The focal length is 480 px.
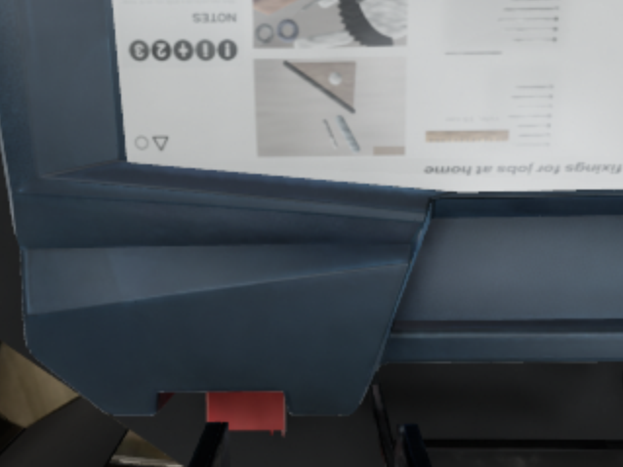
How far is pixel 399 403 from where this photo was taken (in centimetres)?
26.1

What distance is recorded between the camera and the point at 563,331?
0.545 ft

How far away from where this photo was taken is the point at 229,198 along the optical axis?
148 mm

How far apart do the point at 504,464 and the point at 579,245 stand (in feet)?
0.32

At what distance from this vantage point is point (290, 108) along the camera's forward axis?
14.6 centimetres

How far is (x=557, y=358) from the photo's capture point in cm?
16.8

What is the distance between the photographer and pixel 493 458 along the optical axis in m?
0.20

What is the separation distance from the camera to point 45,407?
1.08 m

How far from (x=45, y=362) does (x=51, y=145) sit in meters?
0.07

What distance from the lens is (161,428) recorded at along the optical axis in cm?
26.7

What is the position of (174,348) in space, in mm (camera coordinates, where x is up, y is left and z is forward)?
(-38, 45, 159)

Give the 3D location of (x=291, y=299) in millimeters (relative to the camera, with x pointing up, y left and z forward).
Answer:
(-21, 6, 155)

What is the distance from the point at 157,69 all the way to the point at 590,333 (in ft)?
0.54

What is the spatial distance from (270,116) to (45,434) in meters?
1.02

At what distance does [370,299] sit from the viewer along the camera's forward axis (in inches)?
6.08

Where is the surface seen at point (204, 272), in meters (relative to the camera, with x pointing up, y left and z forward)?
(-0.012, 0.034, 0.154)

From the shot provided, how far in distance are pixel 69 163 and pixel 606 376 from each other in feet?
0.89

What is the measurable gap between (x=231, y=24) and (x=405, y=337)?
4.50 inches
